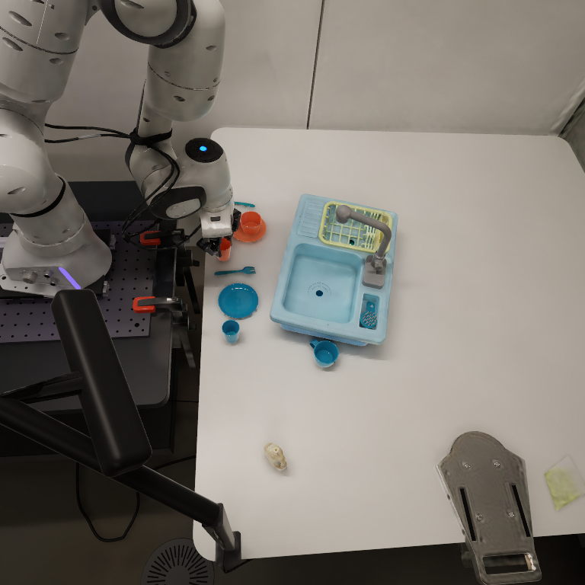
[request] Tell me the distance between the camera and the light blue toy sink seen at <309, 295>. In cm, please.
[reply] 109.6 cm
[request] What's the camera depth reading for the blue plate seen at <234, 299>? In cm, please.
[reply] 111.1 cm
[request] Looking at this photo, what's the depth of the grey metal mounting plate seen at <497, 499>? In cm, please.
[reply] 90.4 cm
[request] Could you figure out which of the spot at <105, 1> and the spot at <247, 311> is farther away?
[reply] The spot at <247, 311>
